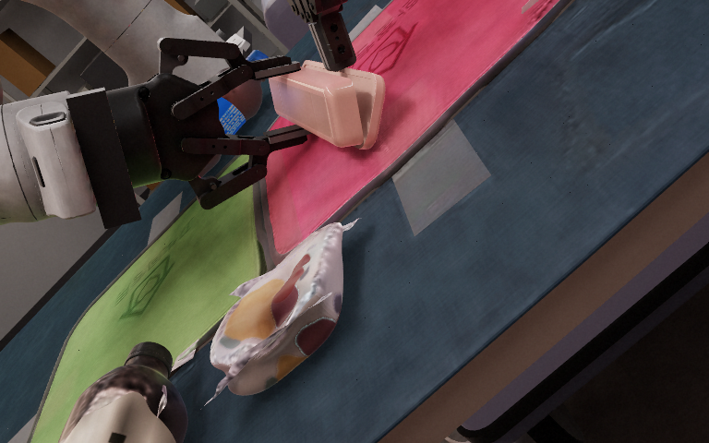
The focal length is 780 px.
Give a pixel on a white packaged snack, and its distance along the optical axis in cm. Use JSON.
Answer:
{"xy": [280, 328], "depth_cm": 40.3}

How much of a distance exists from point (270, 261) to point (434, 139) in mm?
142

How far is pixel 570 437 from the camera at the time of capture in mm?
1186

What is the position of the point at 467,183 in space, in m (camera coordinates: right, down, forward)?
(0.060, -0.020, 0.413)

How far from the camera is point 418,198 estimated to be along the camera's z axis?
0.443 metres

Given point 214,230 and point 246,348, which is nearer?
point 246,348

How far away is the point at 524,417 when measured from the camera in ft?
3.663

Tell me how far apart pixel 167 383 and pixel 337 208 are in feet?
0.497

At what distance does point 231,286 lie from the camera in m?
0.565

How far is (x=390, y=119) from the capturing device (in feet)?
1.780

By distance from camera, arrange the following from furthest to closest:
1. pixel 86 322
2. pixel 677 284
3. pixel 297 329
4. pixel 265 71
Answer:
1. pixel 677 284
2. pixel 86 322
3. pixel 265 71
4. pixel 297 329

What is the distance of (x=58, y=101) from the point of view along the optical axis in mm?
556

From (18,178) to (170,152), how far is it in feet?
0.363

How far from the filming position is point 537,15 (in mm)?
476

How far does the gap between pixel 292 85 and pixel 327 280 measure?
0.757ft

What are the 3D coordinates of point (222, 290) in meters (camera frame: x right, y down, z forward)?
(-0.096, 0.050, 0.572)

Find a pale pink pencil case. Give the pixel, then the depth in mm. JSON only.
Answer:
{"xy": [326, 100], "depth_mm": 509}

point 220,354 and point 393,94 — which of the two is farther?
point 393,94

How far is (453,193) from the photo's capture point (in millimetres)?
417
